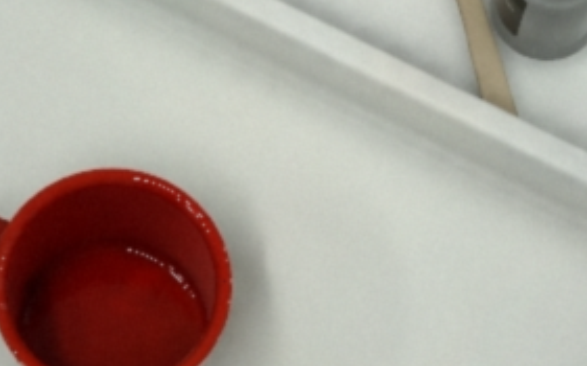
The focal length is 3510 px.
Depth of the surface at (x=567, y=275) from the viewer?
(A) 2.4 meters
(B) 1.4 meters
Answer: B
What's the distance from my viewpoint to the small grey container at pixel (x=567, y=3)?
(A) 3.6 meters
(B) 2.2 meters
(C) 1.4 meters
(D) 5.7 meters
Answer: C
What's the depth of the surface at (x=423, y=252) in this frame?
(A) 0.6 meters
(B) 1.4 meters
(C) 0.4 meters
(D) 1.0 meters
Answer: B
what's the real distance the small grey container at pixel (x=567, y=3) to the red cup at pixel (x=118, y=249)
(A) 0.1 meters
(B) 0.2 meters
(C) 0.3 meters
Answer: B
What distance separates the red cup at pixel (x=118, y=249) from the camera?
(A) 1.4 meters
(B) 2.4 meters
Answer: A
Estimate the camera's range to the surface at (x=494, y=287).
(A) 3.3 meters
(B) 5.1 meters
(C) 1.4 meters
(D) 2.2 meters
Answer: C
